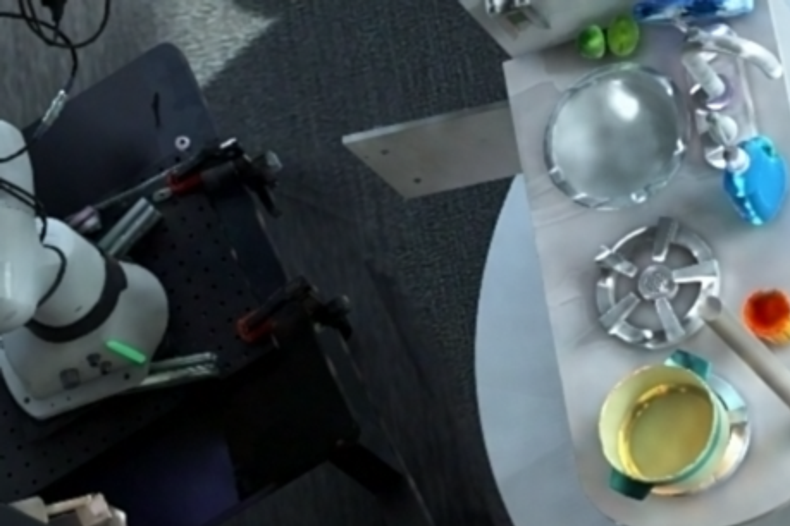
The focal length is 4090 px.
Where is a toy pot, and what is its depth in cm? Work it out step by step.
Pixel: (642, 422)
Opposite edges: (651, 366), (677, 493)
Size in the image = √((677 − 651)² + (493 − 366)²) = 130 px
Real size ≈ 13.3 cm
Depth = focal length × real size / size in the image = 4090 × 13.3 / 130 = 418.4 cm
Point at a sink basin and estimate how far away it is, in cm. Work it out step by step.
Pixel: (644, 112)
Opposite edges: (561, 191), (671, 80)
Size in the image = √((671 − 561)² + (191 − 80)²) = 156 px
Real size ≈ 16.6 cm
Depth = focal length × real size / size in the image = 4090 × 16.6 / 156 = 435.2 cm
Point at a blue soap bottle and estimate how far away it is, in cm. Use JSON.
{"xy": [765, 189], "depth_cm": 419.9}
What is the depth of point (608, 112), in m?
4.404
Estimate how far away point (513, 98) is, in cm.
440.0
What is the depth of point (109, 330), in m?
4.827
